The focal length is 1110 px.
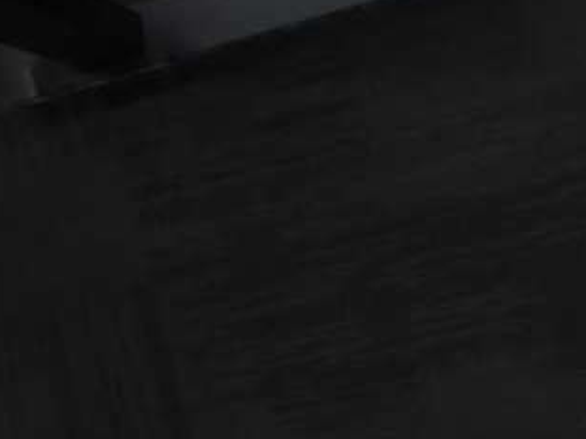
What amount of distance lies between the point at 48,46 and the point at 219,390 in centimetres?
47.1

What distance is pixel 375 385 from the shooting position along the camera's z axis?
4.362 feet

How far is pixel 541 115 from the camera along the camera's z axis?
4.234ft

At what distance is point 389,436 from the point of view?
4.359 ft

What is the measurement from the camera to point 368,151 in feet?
4.342

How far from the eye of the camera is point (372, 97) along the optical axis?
1.321 meters

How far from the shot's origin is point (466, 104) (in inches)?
51.34

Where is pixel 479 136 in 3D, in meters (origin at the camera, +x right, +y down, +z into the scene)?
(0.220, -0.098, 1.303)

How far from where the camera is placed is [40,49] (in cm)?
113.0

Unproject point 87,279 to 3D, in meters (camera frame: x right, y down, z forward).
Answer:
(-0.249, 0.074, 1.381)

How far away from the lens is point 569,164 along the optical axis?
4.222ft

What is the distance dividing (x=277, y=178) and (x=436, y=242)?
20.4 centimetres

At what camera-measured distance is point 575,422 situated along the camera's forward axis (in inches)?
50.92

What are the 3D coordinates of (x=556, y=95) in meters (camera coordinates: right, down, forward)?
(0.308, -0.145, 1.287)
